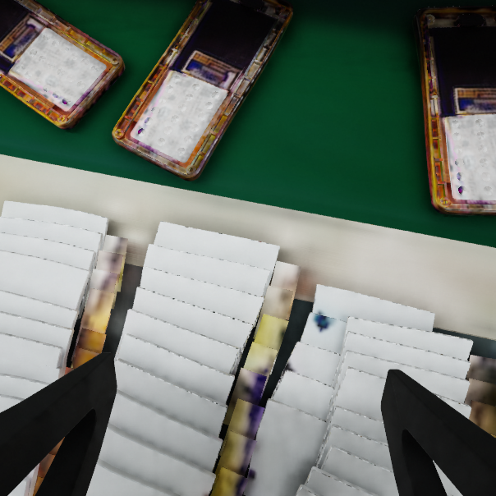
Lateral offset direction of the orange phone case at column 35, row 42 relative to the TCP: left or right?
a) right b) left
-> b
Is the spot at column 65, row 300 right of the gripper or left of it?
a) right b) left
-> b
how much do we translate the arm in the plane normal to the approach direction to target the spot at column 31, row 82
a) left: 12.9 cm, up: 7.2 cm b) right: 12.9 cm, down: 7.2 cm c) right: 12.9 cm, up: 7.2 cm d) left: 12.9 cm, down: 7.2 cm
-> a
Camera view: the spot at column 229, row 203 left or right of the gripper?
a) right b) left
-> b
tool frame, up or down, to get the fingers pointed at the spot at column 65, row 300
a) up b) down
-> b
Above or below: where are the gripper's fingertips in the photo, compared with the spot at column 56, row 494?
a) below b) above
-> b
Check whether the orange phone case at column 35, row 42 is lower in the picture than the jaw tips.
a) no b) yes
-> a
